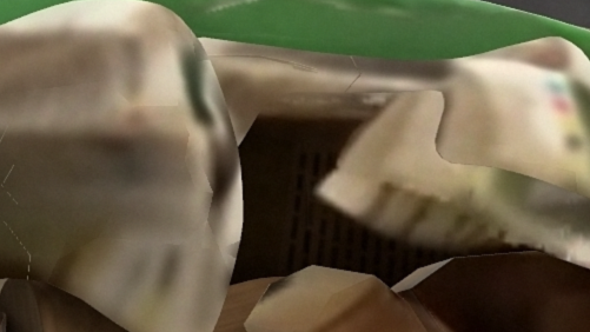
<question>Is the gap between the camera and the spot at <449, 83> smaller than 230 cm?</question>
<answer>Yes</answer>
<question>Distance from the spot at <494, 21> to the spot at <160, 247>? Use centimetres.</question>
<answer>Roughly 9.7 cm</answer>
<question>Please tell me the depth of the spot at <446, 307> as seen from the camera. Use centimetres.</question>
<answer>Roughly 109.5 cm</answer>
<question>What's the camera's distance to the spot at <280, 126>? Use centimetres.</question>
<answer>Roughly 113.9 cm</answer>
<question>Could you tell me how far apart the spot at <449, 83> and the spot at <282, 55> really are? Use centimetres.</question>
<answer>Roughly 4.7 cm</answer>
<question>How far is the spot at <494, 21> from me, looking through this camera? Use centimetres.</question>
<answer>Roughly 112.4 cm</answer>
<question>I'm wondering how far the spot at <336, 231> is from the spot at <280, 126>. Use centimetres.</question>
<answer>Roughly 3.0 cm</answer>
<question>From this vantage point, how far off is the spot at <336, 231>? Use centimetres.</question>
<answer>Roughly 115.1 cm</answer>
